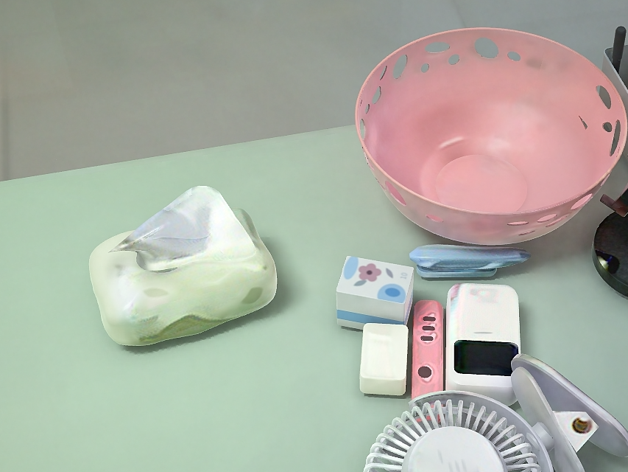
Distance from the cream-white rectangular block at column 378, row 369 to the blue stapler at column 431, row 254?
14.1 cm.

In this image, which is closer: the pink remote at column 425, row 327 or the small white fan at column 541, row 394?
The small white fan.

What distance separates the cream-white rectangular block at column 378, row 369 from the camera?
98.2 cm.

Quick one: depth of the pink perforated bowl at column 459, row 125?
118.9 cm.

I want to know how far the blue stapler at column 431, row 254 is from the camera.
106.3 cm.

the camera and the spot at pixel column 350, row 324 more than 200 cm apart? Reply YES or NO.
NO.

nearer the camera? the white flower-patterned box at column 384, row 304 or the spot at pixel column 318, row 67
The white flower-patterned box at column 384, row 304.

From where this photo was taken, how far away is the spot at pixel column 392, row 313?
101.1 cm.

